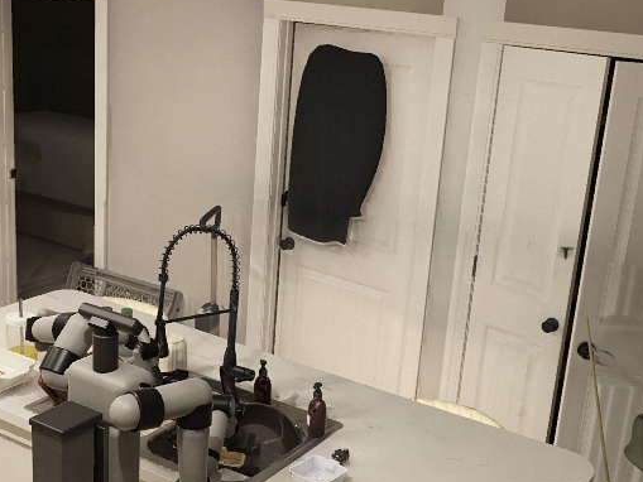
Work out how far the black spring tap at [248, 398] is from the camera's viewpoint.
About 3.02 metres.
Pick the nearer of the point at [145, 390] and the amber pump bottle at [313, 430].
The point at [145, 390].
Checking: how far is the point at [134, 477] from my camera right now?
About 2.27 metres.
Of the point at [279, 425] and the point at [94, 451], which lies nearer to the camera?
The point at [94, 451].
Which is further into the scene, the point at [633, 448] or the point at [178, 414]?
The point at [633, 448].
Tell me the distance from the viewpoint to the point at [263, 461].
About 2.88 metres.
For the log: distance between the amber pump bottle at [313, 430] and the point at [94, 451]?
About 0.80 metres.
